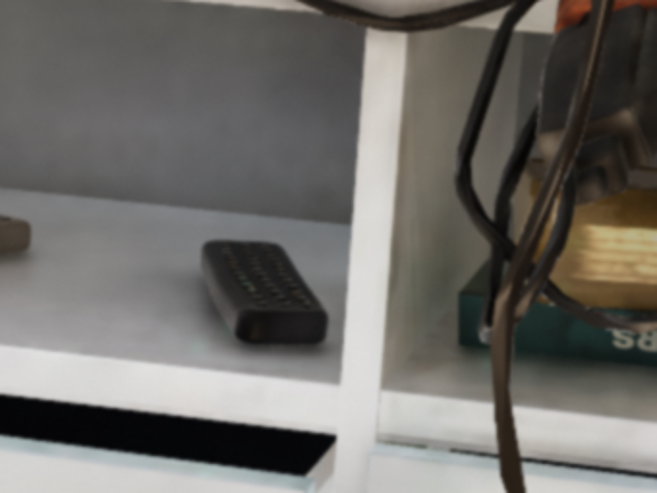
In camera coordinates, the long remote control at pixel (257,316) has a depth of 86.8 centimeters.
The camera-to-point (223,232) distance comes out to 119.3 centimeters.
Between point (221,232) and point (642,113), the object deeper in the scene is point (221,232).
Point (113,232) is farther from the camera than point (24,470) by 35.3 centimeters.
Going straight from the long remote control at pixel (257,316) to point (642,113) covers 33.2 centimeters.
